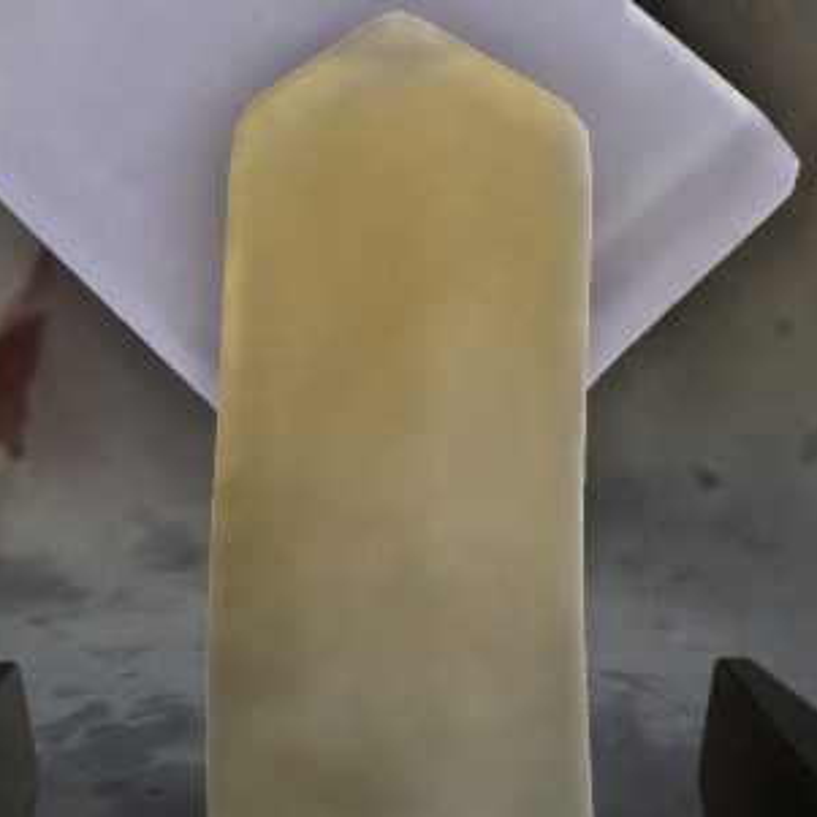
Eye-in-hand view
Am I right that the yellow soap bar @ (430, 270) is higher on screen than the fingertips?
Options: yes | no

yes

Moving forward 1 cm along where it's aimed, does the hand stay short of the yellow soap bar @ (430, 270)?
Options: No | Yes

Yes

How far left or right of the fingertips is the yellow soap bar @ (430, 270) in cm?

0.6 cm right.

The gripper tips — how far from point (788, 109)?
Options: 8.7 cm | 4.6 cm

8.7 cm

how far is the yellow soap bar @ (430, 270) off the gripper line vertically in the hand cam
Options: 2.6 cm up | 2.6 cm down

2.6 cm up

